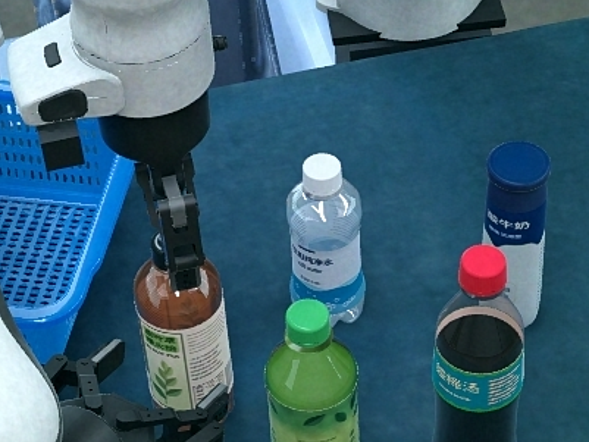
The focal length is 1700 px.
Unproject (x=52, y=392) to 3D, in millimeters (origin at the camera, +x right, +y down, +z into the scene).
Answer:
(-146, 104, 1020)

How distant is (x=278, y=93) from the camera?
5.289 feet

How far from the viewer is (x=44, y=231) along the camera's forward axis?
4.923ft

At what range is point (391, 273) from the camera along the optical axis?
1446mm

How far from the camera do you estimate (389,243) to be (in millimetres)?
1471

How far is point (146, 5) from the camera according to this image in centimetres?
100.6

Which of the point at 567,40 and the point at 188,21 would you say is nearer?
the point at 188,21

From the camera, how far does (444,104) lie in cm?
158.9

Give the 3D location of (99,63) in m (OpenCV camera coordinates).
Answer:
(-0.121, -0.097, 1.047)

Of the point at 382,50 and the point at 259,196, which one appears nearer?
the point at 259,196

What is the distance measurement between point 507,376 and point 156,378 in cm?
28.1

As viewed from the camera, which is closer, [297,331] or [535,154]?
[297,331]

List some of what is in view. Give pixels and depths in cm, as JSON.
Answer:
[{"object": "green bottle", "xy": [304, 426], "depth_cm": 119.2}, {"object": "dark drink bottle", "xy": [492, 347], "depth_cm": 115.0}, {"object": "clear water bottle", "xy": [313, 256], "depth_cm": 133.8}]

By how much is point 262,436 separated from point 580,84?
1.630 feet

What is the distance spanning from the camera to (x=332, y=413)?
1.185m

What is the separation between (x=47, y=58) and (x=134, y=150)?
0.276 ft

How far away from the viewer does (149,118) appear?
3.544 feet

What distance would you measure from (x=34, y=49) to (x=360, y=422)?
43.2 centimetres
